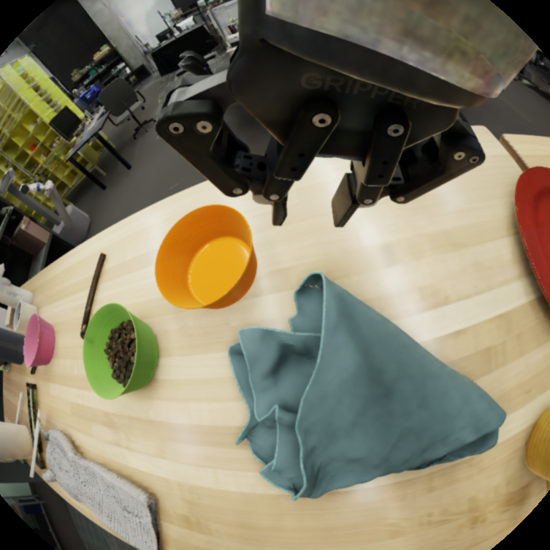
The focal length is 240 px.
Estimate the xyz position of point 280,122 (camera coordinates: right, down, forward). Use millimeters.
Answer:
(2, -52, 71)

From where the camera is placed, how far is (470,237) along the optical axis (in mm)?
205

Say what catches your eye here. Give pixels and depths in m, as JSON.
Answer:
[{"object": "grey knitted cloth", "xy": [112, 492], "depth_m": 0.184}, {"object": "orange bowl", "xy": [220, 242], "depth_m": 0.291}, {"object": "teal towel", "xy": [339, 420], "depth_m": 0.149}, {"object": "green bowl", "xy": [100, 381], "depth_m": 0.234}, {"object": "pink bowl", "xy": [44, 337], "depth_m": 0.313}]

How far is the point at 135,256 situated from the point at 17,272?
1657mm

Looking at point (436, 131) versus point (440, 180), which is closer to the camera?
point (436, 131)

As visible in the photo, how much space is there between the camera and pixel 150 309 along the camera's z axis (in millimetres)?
291

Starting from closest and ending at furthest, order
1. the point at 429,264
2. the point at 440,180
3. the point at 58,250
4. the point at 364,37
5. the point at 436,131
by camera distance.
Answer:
the point at 364,37
the point at 436,131
the point at 440,180
the point at 429,264
the point at 58,250

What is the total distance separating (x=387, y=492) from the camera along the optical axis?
0.14m

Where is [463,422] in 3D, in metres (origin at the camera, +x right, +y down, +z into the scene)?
(0.135, 0.105, 0.112)

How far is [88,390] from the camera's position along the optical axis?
277 mm

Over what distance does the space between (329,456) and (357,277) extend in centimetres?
16.6

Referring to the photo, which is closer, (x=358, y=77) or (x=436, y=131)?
(x=358, y=77)

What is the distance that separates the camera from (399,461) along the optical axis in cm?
12.2

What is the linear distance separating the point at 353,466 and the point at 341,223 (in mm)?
187

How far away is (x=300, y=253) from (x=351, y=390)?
0.15 meters

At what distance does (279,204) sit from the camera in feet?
0.42

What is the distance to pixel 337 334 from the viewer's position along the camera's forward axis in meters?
0.18

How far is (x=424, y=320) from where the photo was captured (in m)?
0.20
